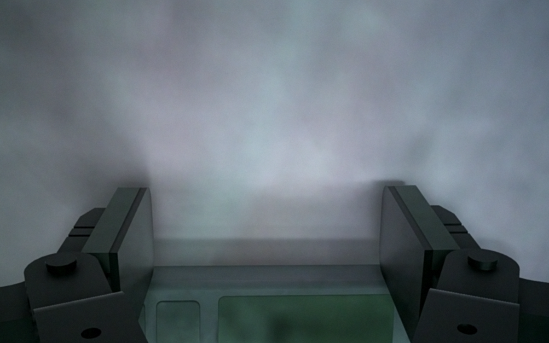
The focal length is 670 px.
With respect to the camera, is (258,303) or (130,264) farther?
(258,303)

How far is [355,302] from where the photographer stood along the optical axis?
0.155 meters

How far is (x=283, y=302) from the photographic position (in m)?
0.154

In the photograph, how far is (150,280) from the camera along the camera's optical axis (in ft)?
0.502

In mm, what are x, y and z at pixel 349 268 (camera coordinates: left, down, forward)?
(-18, 23, 160)

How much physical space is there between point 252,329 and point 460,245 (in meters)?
0.053

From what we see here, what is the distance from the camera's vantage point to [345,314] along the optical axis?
15.5 centimetres

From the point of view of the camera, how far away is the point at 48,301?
0.100m

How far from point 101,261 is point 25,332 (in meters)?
0.018

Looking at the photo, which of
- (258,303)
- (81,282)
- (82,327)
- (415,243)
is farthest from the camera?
(258,303)

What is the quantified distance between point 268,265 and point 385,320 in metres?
0.030

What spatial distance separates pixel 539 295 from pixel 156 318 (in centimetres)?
8.4

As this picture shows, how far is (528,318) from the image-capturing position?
107 millimetres

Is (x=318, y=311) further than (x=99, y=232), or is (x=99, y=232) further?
(x=318, y=311)

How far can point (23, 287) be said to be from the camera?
4.50 inches

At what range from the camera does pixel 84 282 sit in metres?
0.106

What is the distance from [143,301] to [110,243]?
27 millimetres

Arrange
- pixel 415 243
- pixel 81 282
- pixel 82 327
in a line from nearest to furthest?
pixel 82 327 < pixel 81 282 < pixel 415 243

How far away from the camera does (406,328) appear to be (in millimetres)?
134

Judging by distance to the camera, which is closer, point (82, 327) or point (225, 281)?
point (82, 327)

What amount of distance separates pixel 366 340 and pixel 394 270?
2.3 cm

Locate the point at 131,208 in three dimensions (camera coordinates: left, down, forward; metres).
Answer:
(0.030, 0.008, 0.138)

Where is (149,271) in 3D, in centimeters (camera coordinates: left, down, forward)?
(2.9, 2.3, 15.2)
